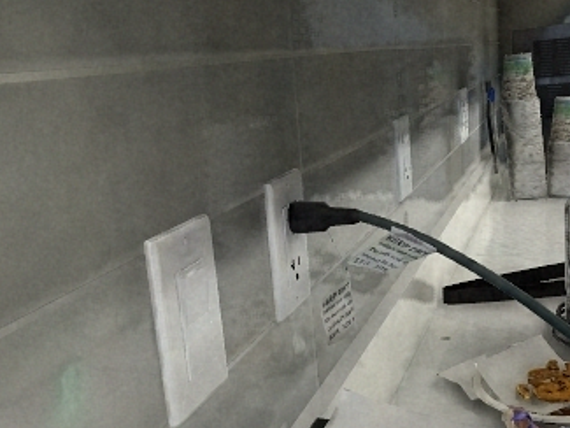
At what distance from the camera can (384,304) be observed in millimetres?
834

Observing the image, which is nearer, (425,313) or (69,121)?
(69,121)

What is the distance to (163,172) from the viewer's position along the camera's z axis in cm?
37.8

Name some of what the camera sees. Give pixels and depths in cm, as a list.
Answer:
- black wall plug (316,221): 52.5 cm
- wall outlet (281,253): 52.8 cm
- napkin (504,379): 80.2 cm
- power cord (407,242): 51.9 cm

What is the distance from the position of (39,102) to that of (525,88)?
63.69 inches

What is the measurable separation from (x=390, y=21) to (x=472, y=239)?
27.92 inches

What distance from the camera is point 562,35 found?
1.760 metres

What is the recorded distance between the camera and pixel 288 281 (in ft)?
1.777

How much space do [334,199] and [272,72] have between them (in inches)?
7.23

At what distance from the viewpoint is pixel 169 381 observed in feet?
1.234

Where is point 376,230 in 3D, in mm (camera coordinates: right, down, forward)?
(109, 20, 821)

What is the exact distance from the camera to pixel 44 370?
0.937ft

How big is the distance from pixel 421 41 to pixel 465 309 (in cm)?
43.0

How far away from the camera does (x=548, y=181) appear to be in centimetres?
178.6

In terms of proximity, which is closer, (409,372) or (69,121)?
(69,121)

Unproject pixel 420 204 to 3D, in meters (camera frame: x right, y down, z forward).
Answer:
(0.209, -0.015, 1.068)

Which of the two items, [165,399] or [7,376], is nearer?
[7,376]

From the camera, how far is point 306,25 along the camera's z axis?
595mm
